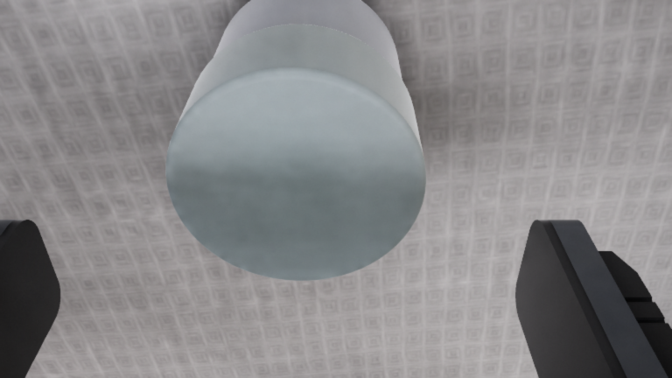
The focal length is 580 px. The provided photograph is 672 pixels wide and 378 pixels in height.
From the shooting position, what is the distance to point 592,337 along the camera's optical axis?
0.249ft

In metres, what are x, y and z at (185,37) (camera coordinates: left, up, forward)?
(0.040, 0.040, 0.154)

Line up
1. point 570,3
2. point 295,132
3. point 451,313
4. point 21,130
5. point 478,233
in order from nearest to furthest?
point 295,132, point 570,3, point 21,130, point 478,233, point 451,313

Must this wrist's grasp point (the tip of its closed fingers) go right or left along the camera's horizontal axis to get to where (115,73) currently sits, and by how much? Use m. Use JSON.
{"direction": "left", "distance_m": 0.052}

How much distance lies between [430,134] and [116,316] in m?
0.138

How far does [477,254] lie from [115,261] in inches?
4.96

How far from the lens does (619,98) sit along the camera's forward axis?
0.164 meters

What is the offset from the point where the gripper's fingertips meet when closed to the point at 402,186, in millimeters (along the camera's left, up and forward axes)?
(-22, 9, 5)

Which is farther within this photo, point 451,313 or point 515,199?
point 451,313

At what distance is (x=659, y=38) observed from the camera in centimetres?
15.3

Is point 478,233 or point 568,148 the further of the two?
point 478,233

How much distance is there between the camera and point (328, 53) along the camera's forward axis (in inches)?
4.21

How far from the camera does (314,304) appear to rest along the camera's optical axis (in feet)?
0.706

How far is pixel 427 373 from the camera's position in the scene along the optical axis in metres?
0.240

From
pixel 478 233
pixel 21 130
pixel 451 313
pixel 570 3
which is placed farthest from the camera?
pixel 451 313

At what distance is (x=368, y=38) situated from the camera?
12.7 centimetres

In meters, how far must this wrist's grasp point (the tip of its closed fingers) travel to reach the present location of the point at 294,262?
0.019

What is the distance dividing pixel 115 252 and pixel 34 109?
0.186 ft

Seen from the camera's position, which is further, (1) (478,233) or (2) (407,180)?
(1) (478,233)

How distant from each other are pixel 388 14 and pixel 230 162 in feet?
0.215

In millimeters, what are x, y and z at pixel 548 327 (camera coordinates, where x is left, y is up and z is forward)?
(-34, -22, 92)

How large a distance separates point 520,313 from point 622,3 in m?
0.091

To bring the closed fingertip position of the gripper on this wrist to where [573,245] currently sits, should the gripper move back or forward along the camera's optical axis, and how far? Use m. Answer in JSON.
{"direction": "back", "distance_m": 0.019}

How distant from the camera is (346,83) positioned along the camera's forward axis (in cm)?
10.1

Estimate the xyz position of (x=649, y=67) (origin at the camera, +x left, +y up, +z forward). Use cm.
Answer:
(-8.6, 3.3, 15.8)

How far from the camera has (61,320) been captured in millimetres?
222

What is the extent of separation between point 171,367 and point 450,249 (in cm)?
12.6
